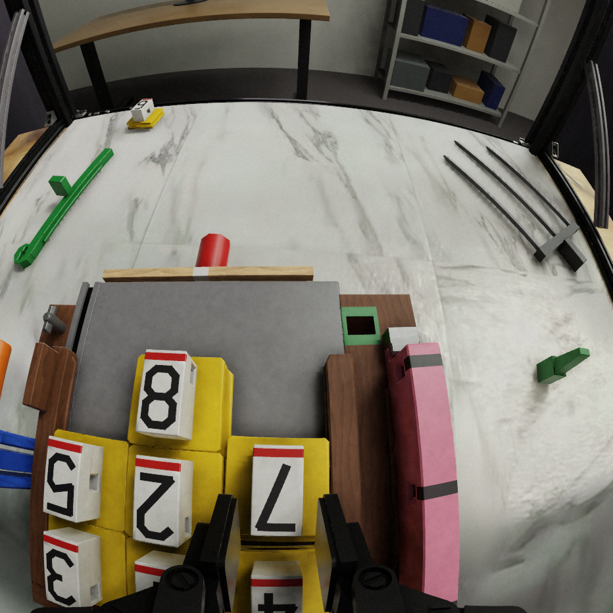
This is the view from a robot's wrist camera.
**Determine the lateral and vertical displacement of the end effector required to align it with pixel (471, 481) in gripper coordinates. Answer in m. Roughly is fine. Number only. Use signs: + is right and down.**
[+0.16, +0.06]

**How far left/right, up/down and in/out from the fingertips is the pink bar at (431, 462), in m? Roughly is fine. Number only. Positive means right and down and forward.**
[+0.07, -0.02, +0.01]

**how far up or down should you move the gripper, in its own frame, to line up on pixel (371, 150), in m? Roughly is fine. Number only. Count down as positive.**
-0.29

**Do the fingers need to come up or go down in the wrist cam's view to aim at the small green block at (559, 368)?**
up

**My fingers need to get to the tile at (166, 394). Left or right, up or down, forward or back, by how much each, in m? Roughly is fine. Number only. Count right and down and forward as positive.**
[-0.05, -0.05, +0.02]

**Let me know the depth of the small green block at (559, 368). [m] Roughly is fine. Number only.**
0.21

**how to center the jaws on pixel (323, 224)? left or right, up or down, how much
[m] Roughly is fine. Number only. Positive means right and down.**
[+0.05, -0.16]

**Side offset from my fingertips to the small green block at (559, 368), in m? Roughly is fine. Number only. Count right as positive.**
+0.26

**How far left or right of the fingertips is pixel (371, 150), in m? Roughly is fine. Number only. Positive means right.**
+0.13

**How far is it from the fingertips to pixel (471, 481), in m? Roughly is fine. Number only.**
0.19

